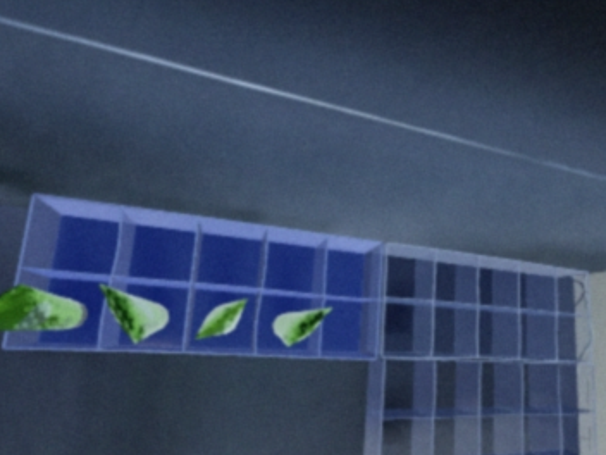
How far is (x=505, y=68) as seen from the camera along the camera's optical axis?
142mm

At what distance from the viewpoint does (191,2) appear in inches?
5.68

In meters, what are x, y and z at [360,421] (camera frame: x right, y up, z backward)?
(0.072, -0.232, -0.428)

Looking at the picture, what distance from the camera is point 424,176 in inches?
9.72

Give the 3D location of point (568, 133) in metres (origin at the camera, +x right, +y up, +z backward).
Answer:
(0.134, 0.047, -0.175)

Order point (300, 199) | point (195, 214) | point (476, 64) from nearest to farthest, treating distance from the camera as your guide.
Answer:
1. point (476, 64)
2. point (300, 199)
3. point (195, 214)

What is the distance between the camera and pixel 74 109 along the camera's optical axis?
0.23 m

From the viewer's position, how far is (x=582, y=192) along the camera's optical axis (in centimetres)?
23.6

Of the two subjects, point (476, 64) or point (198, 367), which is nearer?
point (476, 64)

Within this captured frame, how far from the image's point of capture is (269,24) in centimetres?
14.7

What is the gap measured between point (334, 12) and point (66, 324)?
13.88 inches

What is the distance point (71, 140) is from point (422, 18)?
21.8 cm

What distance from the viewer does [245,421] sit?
1.349 ft

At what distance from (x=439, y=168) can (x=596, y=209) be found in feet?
0.48

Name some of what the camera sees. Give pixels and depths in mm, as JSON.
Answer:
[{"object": "clear divider", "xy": [460, 293], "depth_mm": 473}, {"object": "green tube", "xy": [298, 331], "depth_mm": 305}]

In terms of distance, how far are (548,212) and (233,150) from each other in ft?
0.79

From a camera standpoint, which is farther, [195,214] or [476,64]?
[195,214]

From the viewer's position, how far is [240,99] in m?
0.19
